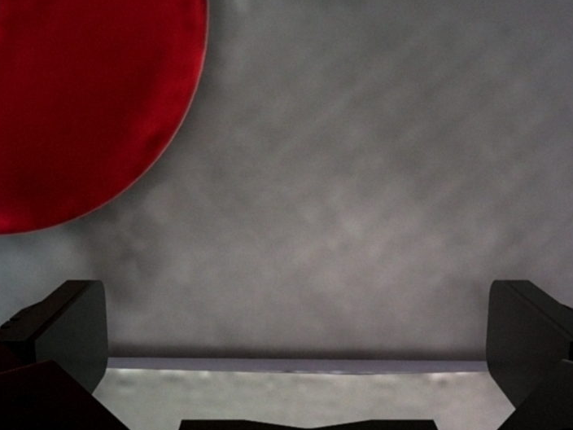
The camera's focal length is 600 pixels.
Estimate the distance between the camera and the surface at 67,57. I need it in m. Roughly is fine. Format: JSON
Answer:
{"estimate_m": 0.12}
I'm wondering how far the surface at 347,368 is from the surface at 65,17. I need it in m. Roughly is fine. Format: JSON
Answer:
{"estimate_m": 0.10}
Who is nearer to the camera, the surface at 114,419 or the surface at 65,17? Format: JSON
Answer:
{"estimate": "surface at 114,419"}
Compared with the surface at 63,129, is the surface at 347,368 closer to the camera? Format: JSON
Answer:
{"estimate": false}
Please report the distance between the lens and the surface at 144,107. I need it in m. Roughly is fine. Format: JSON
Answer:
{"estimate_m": 0.12}
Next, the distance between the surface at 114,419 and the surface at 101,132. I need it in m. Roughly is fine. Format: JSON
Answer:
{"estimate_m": 0.08}
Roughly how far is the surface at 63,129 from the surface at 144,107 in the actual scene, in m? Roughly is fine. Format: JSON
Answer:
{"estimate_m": 0.02}
